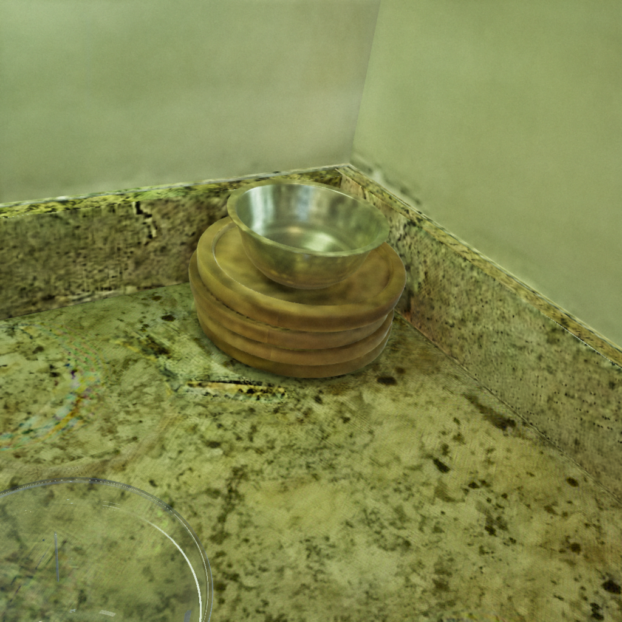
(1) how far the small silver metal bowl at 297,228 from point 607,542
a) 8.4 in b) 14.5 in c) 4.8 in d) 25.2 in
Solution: b
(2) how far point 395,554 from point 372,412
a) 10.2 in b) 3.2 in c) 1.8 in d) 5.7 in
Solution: d
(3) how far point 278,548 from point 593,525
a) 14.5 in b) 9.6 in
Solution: b
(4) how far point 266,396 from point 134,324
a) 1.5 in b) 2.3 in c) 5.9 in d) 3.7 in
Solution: c
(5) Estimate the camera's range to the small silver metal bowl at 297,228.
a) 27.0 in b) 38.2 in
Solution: a
